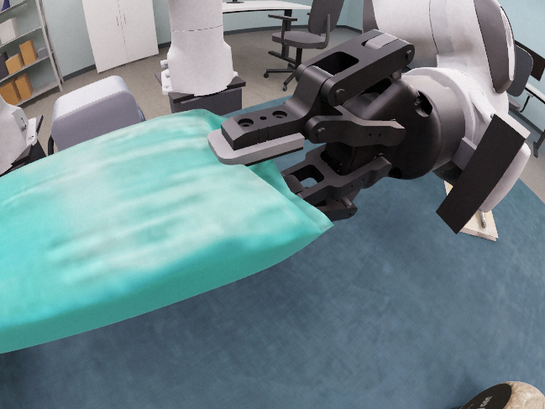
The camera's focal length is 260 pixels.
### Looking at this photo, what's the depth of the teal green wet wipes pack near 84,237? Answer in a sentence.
From the look of it, the teal green wet wipes pack near 84,237 is 3 inches from the camera.

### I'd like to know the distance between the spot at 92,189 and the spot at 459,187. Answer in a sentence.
The straight-line distance between the spot at 92,189 and the spot at 459,187 is 8 inches.

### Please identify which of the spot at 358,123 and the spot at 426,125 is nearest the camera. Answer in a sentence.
For the spot at 358,123 versus the spot at 426,125, closer to the camera is the spot at 358,123.

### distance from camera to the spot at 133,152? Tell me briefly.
The spot at 133,152 sits 4 inches from the camera.

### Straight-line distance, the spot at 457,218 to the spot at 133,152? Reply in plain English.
Straight-line distance, the spot at 457,218 to the spot at 133,152: 8 inches.

